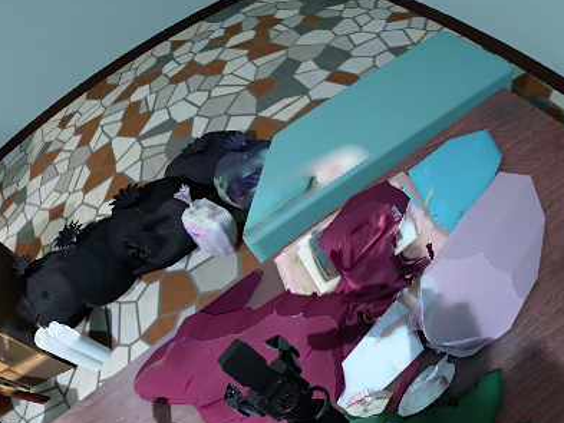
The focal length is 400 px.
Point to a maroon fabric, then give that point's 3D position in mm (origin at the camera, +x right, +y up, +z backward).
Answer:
[365,218], at (218, -19, -1023)

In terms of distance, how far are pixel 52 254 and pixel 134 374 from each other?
1.238 m

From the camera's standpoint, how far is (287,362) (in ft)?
1.947

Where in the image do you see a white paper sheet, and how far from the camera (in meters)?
(382, 354), 0.844 meters

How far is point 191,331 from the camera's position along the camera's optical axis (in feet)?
3.292

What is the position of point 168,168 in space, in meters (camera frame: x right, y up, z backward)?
(-0.682, 0.257, -2.305)

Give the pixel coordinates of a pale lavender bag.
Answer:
(488, 293)

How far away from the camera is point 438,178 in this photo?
1.069 metres

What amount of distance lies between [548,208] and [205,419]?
107.6 centimetres

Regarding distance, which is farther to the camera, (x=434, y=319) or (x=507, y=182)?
(x=507, y=182)

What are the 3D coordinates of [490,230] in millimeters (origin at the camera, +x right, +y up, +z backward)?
(503, -44, -867)

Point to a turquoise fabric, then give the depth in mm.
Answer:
[448,169], 1075 mm

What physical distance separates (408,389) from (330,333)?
22.1cm

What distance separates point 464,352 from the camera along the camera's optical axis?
79.2 cm

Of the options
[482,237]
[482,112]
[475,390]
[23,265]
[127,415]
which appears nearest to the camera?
[475,390]

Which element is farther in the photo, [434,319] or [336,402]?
[336,402]

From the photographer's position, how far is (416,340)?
83.4 centimetres

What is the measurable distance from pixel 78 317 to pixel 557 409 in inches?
85.21

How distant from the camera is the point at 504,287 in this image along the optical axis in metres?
0.783

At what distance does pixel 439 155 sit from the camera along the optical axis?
1.121 m

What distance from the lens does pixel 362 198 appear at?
108.6 centimetres
